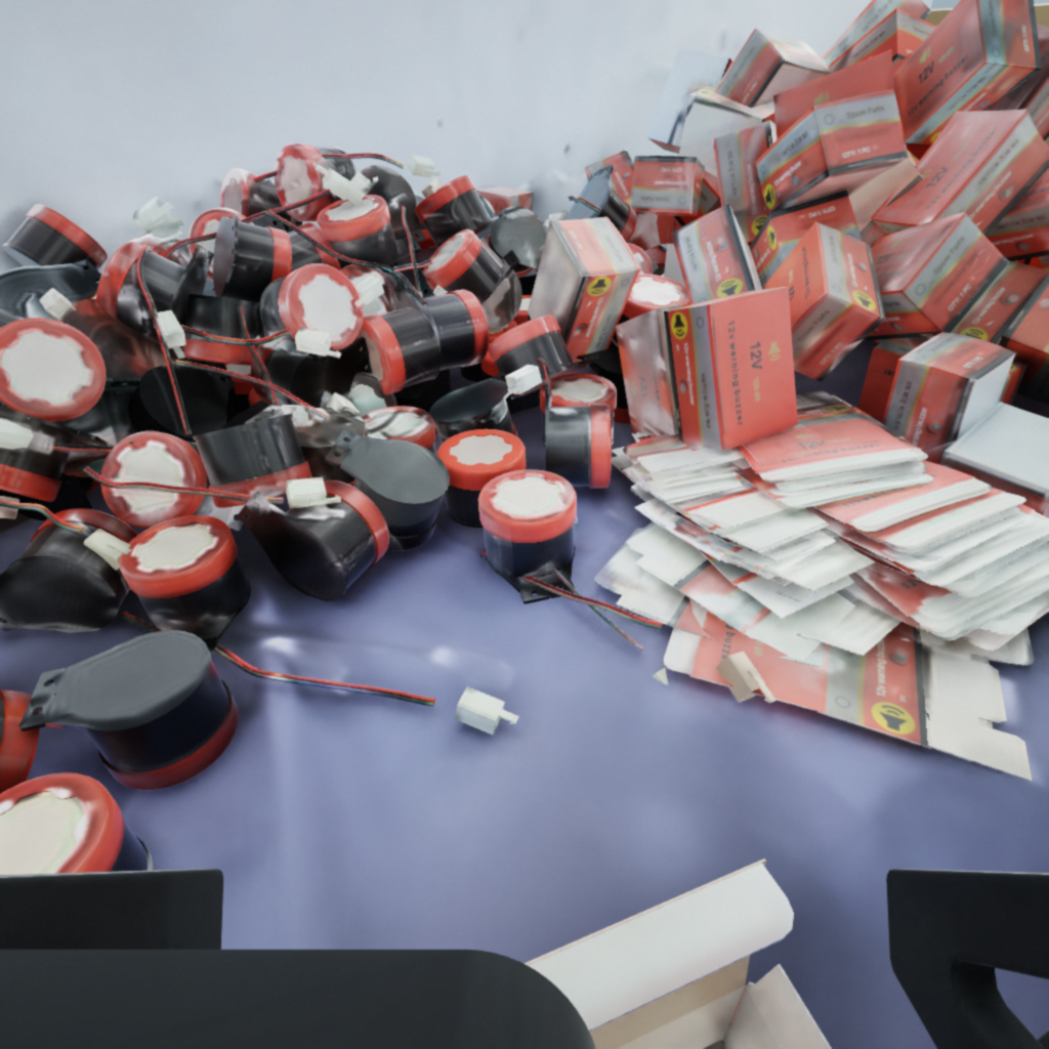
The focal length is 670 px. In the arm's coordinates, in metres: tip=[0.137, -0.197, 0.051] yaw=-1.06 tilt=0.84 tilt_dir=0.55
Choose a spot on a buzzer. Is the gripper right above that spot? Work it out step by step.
Buzzer: pixel (150, 683)
Where the gripper would land: (558, 1005)
Error right in the image ≈ -0.154 m
Error up in the image ≈ 0.128 m
Image right, in the arm's axes = (cos(yaw), sin(yaw)) = (cos(-1.06), sin(-1.06)) = (0.489, -0.872)
Image up, in the arm's axes = (-sin(yaw), cos(yaw)) = (0.872, 0.489)
Move = error right · image right + error up · image up = -0.154 · (0.489, -0.872) + 0.128 · (0.872, 0.489) = (0.036, 0.197) m
Goal = tip + move = (0.137, -0.197) + (0.036, 0.197) = (0.173, 0.000) m
Length of the move = √(0.036² + 0.197²) = 0.200 m
Lined up (within 0.02 m)? 0.200 ≥ 0.02, so no
